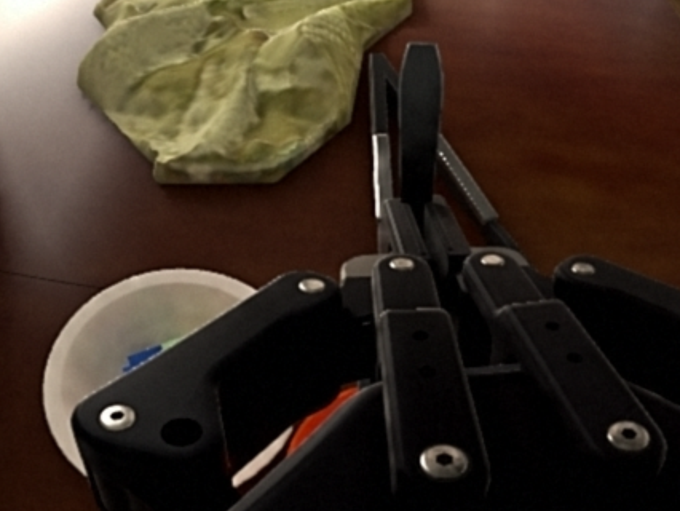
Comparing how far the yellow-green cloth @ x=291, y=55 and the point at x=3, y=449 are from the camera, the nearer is the point at x=3, y=449.
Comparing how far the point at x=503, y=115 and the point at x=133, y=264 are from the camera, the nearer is the point at x=133, y=264.
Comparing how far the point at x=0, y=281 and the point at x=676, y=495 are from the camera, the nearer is the point at x=676, y=495.
